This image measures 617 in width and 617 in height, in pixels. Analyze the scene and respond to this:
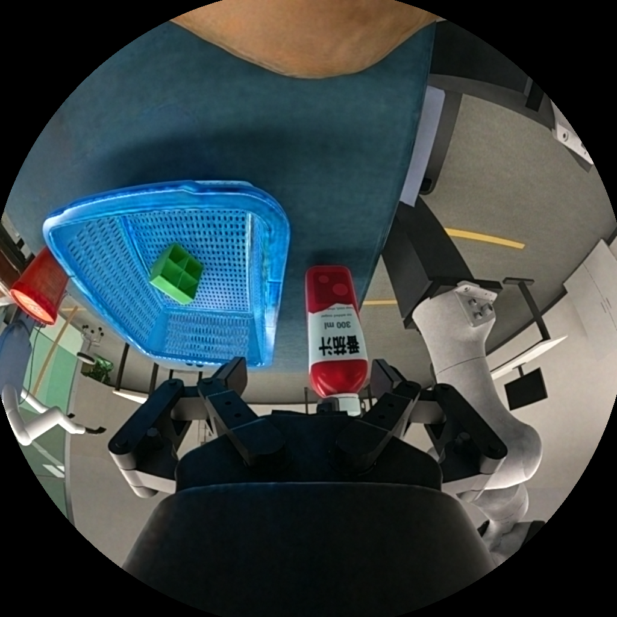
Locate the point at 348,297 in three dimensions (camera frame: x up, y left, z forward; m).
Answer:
(0.012, -0.047, 0.257)

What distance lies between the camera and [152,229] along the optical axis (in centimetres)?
23.3

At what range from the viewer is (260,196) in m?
0.12

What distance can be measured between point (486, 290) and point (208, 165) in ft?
1.73

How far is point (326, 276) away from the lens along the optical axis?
27.5 centimetres

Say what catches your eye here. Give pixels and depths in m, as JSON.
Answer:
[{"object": "green compartment box", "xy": [167, 276], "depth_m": 0.271}, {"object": "blue basket", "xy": [272, 231], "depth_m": 0.147}, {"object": "red white juice bottle", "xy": [323, 296], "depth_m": 0.257}]

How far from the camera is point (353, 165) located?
19.7cm

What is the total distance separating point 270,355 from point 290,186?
253 mm

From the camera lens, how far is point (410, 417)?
0.09 m

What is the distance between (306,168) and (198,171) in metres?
0.12

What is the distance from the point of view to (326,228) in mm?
270

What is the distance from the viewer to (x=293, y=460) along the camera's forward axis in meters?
0.06

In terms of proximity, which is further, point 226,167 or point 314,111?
point 226,167

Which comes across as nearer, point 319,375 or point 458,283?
point 319,375

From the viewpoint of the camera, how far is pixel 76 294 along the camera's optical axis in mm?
325

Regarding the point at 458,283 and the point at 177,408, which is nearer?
the point at 177,408

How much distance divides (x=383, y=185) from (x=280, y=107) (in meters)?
0.14

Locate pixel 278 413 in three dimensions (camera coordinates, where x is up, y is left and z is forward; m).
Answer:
(-0.042, 0.012, 0.081)
